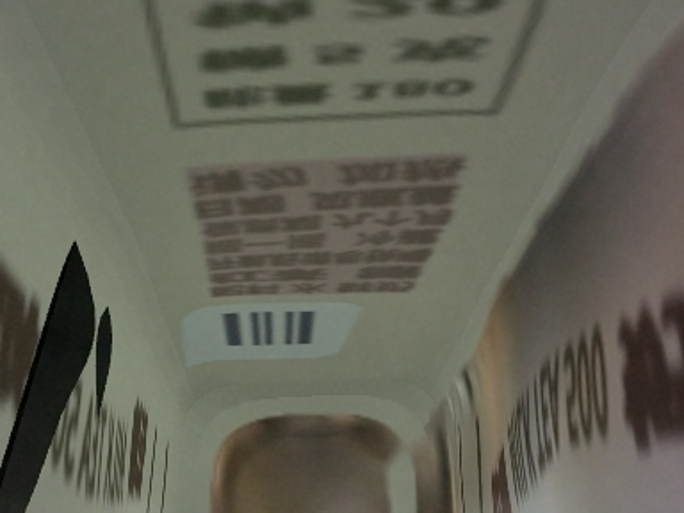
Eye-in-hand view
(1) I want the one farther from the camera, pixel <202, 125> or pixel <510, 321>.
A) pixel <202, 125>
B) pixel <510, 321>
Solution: B)
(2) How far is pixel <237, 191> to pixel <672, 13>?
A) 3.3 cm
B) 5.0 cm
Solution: B)
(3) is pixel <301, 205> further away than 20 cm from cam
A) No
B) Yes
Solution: A)
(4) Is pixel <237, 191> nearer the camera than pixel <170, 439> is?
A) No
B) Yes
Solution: B)
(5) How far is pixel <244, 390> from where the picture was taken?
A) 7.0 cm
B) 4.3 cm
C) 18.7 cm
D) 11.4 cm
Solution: C)
